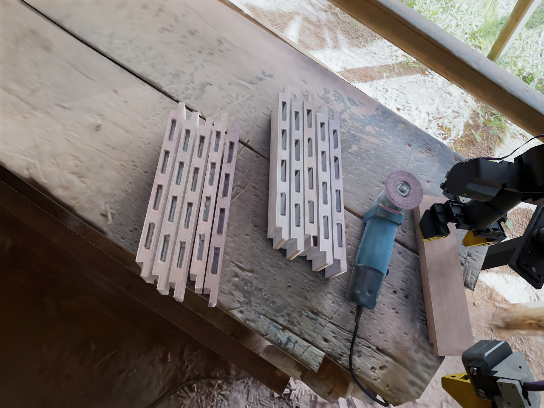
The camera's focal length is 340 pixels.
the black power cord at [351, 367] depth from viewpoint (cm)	60.4
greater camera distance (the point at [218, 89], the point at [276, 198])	point at [218, 89]
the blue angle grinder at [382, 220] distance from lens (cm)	67.0
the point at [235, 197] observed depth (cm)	68.6
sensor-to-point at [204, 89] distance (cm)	76.3
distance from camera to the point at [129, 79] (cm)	73.4
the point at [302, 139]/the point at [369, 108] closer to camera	point at [302, 139]
